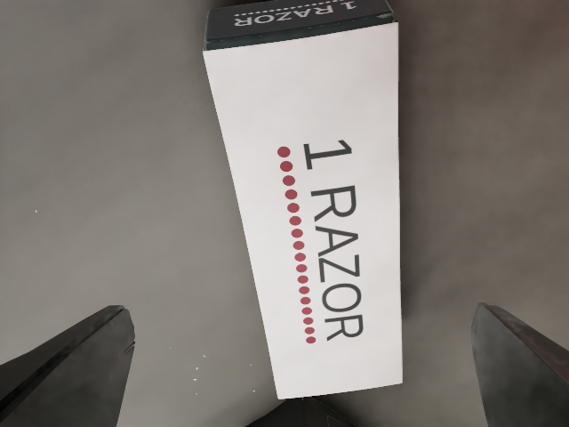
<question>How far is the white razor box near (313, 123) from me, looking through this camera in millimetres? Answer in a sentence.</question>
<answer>Measured from the camera, the white razor box near (313, 123) is 191 mm away.</answer>
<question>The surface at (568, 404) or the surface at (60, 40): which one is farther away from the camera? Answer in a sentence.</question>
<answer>Comparing the surface at (60, 40) and the surface at (568, 404), the more distant object is the surface at (60, 40).</answer>
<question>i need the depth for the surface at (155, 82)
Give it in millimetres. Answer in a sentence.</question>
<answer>The surface at (155, 82) is at a depth of 217 mm.</answer>
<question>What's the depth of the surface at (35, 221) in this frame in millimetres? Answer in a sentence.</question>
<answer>The surface at (35, 221) has a depth from the camera of 248 mm.</answer>
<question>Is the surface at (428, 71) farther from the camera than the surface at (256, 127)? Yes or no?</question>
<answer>yes</answer>
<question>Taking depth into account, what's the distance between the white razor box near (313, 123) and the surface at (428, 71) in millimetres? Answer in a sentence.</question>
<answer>The real-world distance between the white razor box near (313, 123) and the surface at (428, 71) is approximately 59 mm.</answer>
